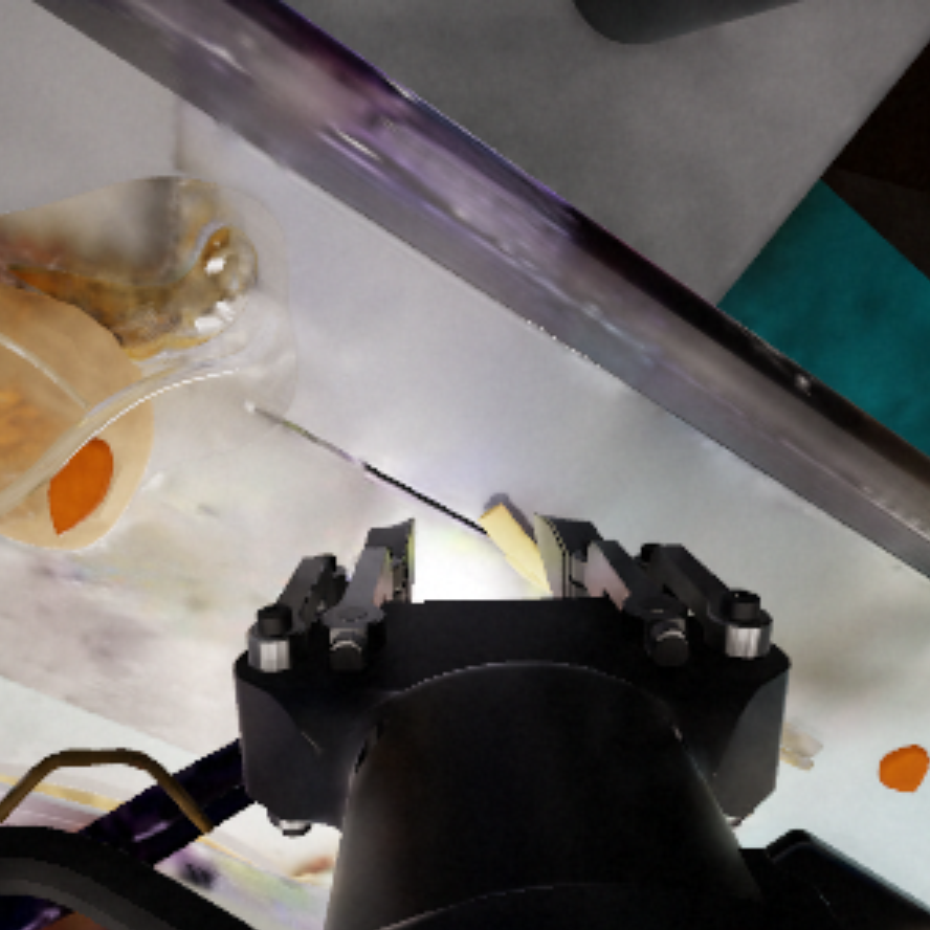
1. Give me the depth of the long tan strip at column 501, row 532.
Options: 29.1 cm | 47.1 cm
29.1 cm
2. Give me the depth of the spot at column 127, row 419.
Options: 50.6 cm | 99.9 cm | 197.3 cm | 25.6 cm
25.6 cm
3. Give me the depth of the spot at column 42, row 243.
Options: 65.7 cm | 24.1 cm | 108.6 cm | 39.8 cm
24.1 cm
4. Give me the depth of the spot at column 61, row 240.
Options: 24.1 cm | 16.8 cm | 11.7 cm
24.1 cm
